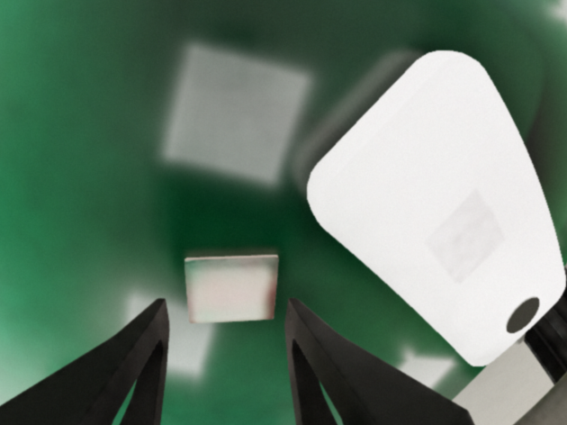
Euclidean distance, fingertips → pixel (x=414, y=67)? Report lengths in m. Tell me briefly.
Measured from the fingertips, pixel (x=414, y=67) is 0.103 m away.

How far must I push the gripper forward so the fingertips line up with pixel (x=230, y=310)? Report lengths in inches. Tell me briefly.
Looking down the gripper's axis, the fingertips are behind pixel (x=230, y=310) by 0.5 in.

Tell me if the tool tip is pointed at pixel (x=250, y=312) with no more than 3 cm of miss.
Yes

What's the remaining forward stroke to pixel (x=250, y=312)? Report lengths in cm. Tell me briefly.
Looking down the gripper's axis, the fingertips are behind pixel (x=250, y=312) by 1.3 cm.

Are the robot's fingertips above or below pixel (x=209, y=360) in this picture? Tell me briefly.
In the picture, the robot's fingertips are above pixel (x=209, y=360).

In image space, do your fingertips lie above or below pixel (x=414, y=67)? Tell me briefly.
In the picture, the fingertips are below pixel (x=414, y=67).

